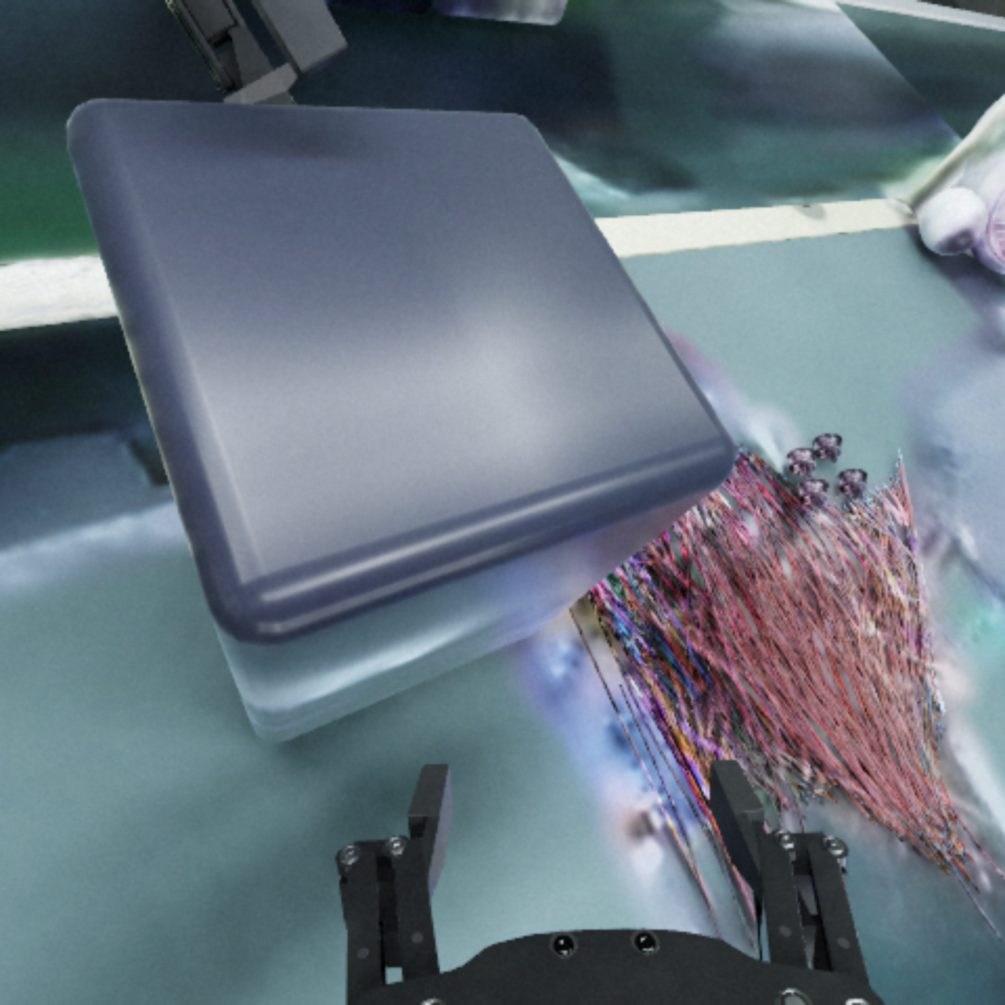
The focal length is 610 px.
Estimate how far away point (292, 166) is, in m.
0.172
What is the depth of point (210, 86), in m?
0.451
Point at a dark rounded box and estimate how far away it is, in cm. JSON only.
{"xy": [359, 505], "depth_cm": 13.3}
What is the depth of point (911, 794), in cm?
36.6
